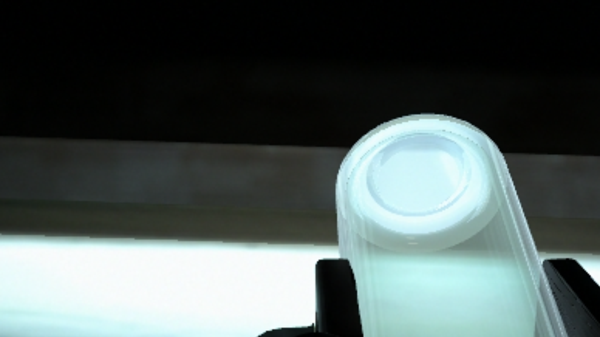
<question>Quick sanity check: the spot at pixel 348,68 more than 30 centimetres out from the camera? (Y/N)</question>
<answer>Y</answer>
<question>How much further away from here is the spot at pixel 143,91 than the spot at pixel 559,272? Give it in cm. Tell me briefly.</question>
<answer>22.2 centimetres, approximately.</answer>
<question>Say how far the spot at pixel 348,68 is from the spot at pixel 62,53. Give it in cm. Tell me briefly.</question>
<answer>Around 14.7 centimetres.</answer>
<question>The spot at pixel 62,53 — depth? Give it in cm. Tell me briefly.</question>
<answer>Its depth is about 40.8 centimetres.</answer>
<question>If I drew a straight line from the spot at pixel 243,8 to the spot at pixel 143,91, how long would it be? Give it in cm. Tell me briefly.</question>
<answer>They're about 6.4 centimetres apart.</answer>
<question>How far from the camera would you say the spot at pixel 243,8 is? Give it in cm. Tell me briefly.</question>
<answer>About 38.7 centimetres.</answer>
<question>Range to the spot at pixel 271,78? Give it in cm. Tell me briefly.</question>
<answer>The spot at pixel 271,78 sits about 39.5 centimetres away.</answer>
